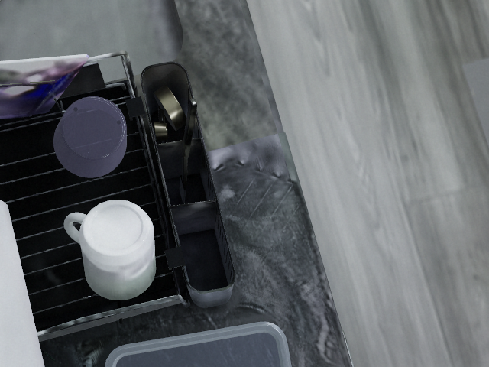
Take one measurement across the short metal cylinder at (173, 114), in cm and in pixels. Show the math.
Actual size ≈ 3.1 cm
Opposite edges: (158, 114), (184, 114)
Size in the image = 184 - 158 = 26 px
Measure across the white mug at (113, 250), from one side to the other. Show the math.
Actual size ≈ 8.4 cm
Opposite edges: (83, 263), (154, 233)
Size in the image = sqrt((154 - 83)^2 + (263 - 233)^2) = 77 px
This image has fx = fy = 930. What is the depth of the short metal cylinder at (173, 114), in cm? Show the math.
Distance = focal length * actual size / size in the image = 930 * 3.1 / 26 = 110.9 cm
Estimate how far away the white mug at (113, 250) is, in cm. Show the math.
Distance = focal length * actual size / size in the image = 930 * 8.4 / 77 = 101.5 cm
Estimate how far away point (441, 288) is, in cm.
204.0
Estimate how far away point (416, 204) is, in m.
2.073
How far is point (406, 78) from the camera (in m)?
2.128
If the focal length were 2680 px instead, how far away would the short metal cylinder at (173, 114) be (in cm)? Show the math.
Distance = focal length * actual size / size in the image = 2680 * 3.1 / 26 = 319.5 cm
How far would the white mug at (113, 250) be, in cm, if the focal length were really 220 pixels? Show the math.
Distance = focal length * actual size / size in the image = 220 * 8.4 / 77 = 24.0 cm
